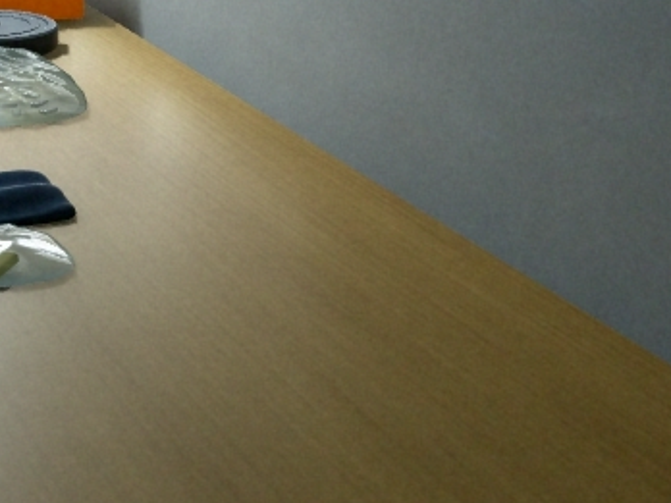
[request] So how far away from us is point <349, 293> in this picture (cm)? Reply in plain English.
[reply] The distance from the camera to point <349, 293> is 83.7 cm.
[request] Which is closer to the camera if you compare point <590, 344> and point <141, 87>? Reply in plain English.
[reply] Between point <590, 344> and point <141, 87>, the one closer to the camera is point <590, 344>.
[request] Find which of point <301, 374> and point <236, 226> lies farther from the camera. Reply in plain English.
[reply] Of the two, point <301, 374> and point <236, 226>, the farther is point <236, 226>.
[request] For this image, determine the depth of point <359, 22>. Answer in cm. Reply in plain English.
[reply] Measured from the camera, point <359, 22> is 104.0 cm away.
